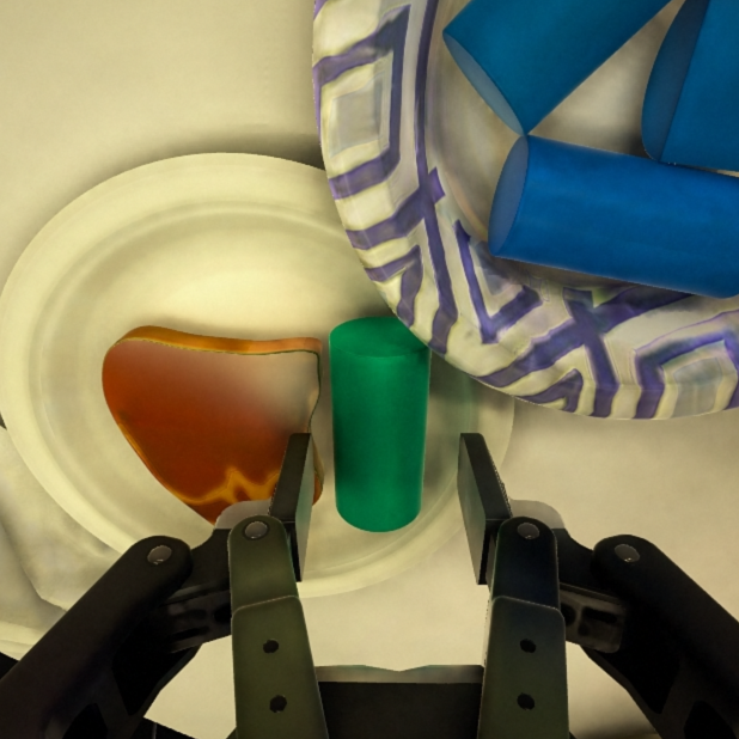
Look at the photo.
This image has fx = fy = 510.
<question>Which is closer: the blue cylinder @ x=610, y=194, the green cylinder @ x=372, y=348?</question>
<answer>the blue cylinder</answer>
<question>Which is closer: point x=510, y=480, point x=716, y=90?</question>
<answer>point x=716, y=90</answer>
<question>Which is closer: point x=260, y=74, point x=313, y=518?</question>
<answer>point x=260, y=74</answer>
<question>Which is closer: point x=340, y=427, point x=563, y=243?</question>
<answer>point x=563, y=243</answer>
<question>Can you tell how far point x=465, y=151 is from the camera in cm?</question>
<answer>13.3 cm</answer>
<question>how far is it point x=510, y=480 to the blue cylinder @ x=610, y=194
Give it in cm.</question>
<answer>10.8 cm</answer>
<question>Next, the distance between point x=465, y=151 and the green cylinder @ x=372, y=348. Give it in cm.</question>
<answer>5.6 cm</answer>
